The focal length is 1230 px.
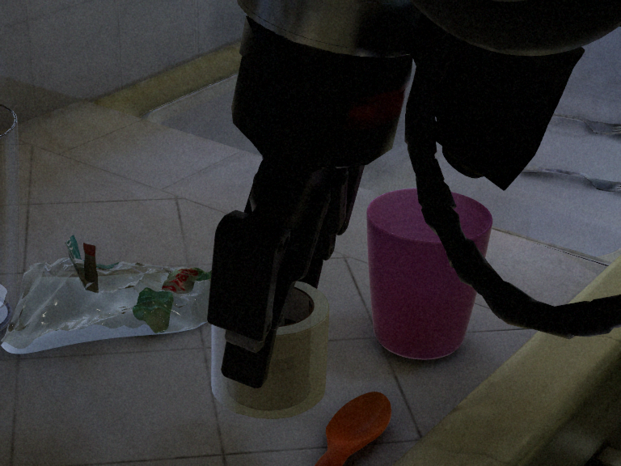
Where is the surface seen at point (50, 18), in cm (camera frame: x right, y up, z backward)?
(-22.3, 18.4, -105.6)

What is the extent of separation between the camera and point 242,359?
0.579 meters

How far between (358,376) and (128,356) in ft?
0.454

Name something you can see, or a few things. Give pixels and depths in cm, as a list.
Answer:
- utensil (613, 188): 140.2 cm
- fork (599, 130): 155.1 cm
- orange spoon (348, 438): 66.4 cm

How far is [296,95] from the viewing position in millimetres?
507

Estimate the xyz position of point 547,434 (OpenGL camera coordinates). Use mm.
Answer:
(128, -108, -664)

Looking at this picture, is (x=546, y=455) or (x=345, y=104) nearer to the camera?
(x=345, y=104)

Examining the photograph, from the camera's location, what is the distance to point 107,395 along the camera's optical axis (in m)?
0.699

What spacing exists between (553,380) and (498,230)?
212mm

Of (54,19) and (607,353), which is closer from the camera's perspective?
(607,353)

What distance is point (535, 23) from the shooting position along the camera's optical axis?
36.5 centimetres

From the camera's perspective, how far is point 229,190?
37.57 inches

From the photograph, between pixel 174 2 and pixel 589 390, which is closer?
pixel 589 390

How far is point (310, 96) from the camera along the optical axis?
1.655ft

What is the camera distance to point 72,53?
3.578 feet

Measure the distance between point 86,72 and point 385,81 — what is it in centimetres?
65.0

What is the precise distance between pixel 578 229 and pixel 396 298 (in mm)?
635

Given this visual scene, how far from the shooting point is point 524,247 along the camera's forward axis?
0.886 m
